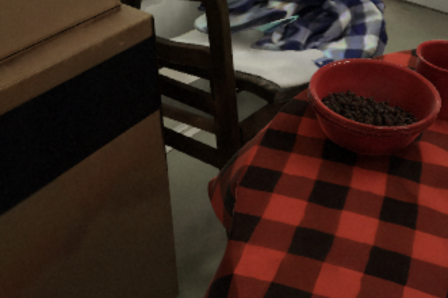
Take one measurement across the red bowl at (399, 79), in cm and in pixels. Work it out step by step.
True size ~ 16.2 cm
Opposite edges: (310, 78), (439, 111)
Apparent size = sqrt((439 - 310)**2 + (111 - 78)**2) = 133 px
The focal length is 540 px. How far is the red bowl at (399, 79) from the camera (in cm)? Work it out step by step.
Distance from the camera = focal length * true size / apparent size = 540 * 16.2 / 133 = 65.8 cm
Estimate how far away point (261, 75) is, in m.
1.093
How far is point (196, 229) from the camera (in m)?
1.578
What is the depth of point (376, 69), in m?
0.738
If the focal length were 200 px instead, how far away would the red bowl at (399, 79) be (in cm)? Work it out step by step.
Distance from the camera = focal length * true size / apparent size = 200 * 16.2 / 133 = 24.4 cm
